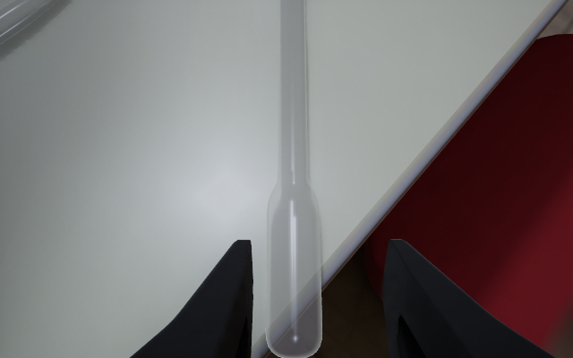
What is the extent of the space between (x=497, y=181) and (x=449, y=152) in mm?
45

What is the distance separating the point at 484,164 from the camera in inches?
17.02

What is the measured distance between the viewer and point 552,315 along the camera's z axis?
1.266 feet

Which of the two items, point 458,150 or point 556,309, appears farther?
point 458,150

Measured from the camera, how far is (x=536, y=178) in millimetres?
425

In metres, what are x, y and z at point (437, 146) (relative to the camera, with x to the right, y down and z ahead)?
(0.044, -0.010, 0.152)

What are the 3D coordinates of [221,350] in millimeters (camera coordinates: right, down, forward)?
(-8, 21, 64)

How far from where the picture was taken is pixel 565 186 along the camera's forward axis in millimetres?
421

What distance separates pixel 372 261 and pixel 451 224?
2.80 inches

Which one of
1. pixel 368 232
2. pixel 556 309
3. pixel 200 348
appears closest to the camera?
pixel 200 348

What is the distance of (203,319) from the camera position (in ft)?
0.223

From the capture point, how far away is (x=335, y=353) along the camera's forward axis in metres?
0.509

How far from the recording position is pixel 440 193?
16.76 inches

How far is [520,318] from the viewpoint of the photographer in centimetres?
38.7

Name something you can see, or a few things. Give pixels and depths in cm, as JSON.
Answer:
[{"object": "clear pipette", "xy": [285, 306], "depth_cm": 12.1}]

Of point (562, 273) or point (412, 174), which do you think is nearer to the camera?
point (412, 174)

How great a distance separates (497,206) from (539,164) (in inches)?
2.10
